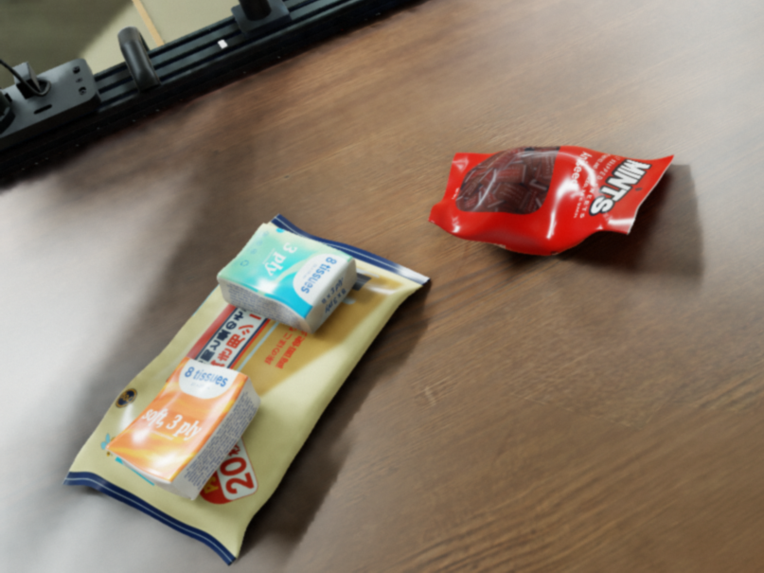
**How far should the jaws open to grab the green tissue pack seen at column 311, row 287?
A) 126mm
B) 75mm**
B) 75mm

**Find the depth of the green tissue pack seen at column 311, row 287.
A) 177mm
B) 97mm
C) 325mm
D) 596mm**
D) 596mm

